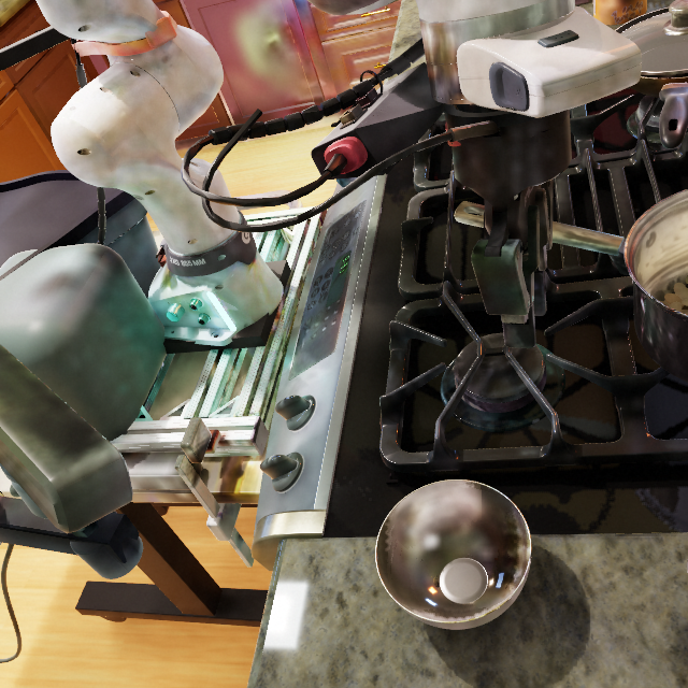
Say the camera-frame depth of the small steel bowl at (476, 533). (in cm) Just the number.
60.9
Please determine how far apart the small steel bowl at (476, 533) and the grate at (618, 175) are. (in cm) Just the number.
50.1
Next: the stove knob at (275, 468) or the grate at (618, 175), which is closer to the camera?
stove knob
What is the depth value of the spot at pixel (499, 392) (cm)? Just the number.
68.4
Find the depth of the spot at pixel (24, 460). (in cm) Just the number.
30.8
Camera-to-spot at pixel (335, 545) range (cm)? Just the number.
65.3
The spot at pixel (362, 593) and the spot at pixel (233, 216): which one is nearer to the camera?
spot at pixel (362, 593)
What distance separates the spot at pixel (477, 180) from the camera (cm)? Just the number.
44.5
